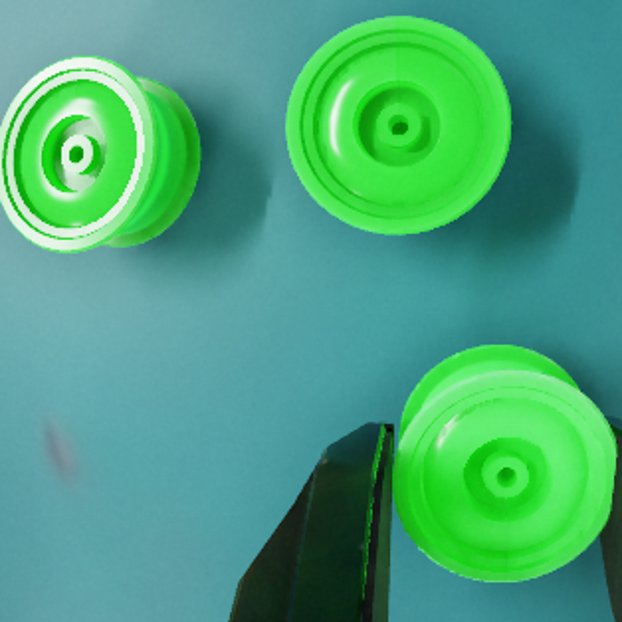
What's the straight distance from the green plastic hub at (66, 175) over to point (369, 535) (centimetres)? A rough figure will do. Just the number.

8

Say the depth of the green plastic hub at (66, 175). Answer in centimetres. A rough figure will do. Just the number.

11

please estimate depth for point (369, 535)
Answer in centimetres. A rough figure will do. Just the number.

7

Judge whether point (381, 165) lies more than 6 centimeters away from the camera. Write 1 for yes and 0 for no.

1

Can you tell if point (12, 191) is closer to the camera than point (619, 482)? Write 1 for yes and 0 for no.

0

